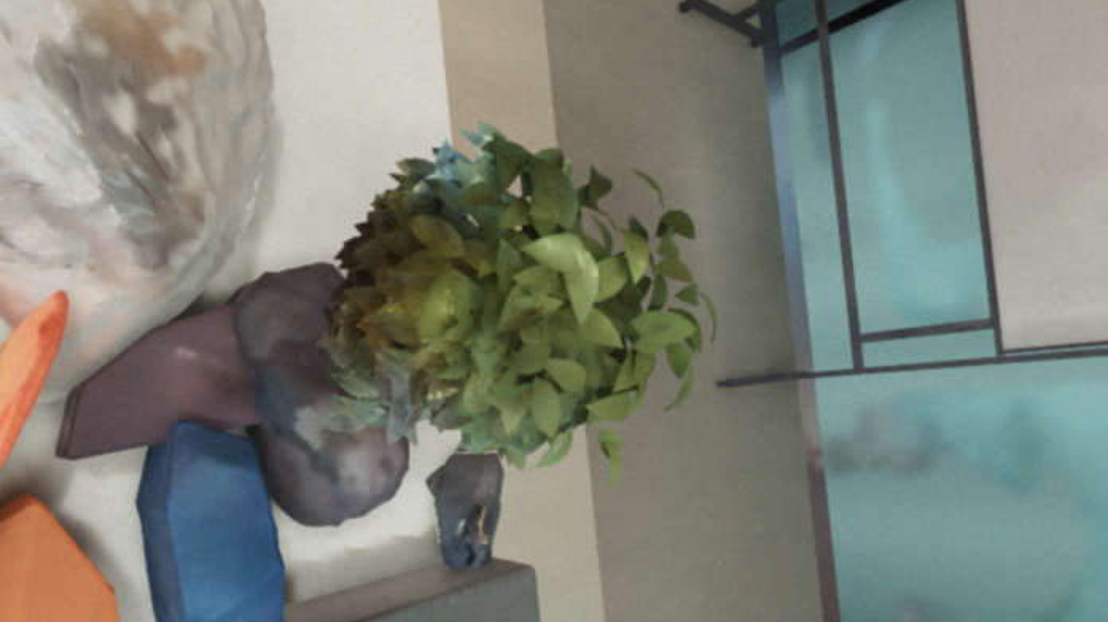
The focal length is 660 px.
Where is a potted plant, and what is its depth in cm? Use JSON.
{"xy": [440, 303], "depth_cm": 33.3}
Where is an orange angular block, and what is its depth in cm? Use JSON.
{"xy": [50, 614], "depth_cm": 34.2}
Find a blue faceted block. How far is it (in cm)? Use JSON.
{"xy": [202, 570], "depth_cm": 37.3}
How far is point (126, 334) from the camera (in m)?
0.404
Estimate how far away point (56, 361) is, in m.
0.387
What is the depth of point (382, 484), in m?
0.481
